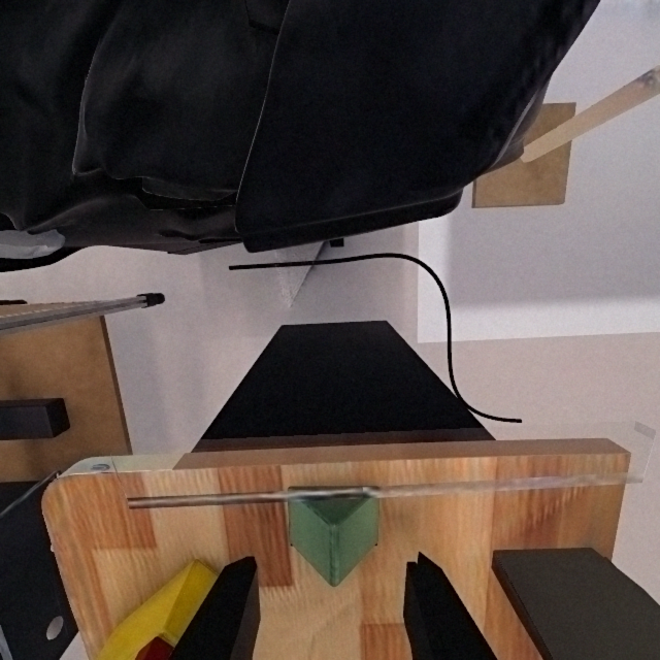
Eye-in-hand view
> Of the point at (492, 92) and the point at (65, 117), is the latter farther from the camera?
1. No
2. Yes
2
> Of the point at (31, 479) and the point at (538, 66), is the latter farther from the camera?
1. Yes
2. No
2
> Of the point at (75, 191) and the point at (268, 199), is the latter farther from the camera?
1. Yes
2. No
2
